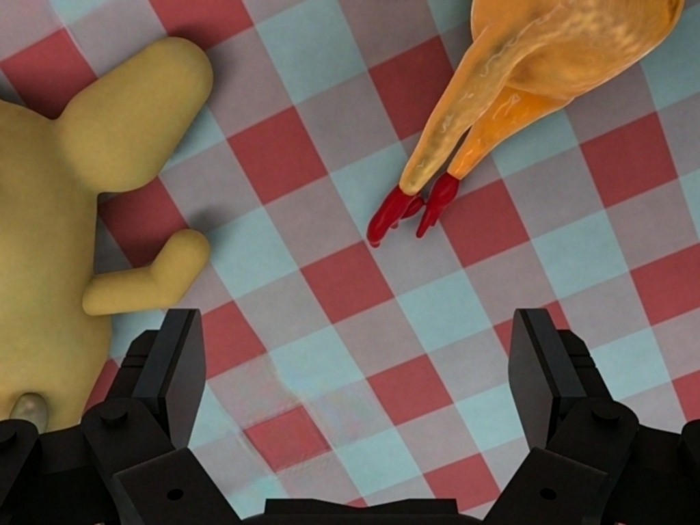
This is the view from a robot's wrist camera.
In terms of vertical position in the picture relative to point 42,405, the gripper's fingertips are further up.
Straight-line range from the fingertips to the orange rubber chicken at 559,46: 18.8 cm.
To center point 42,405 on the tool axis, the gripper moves 14.5 cm left and 12.2 cm down.
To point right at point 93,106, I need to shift 11.3 cm left and 1.0 cm up.
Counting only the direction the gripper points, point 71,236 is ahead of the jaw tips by 15.1 cm.
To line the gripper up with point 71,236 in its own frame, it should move 12.5 cm left and 4.3 cm down.
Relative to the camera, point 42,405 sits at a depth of 36.3 cm.
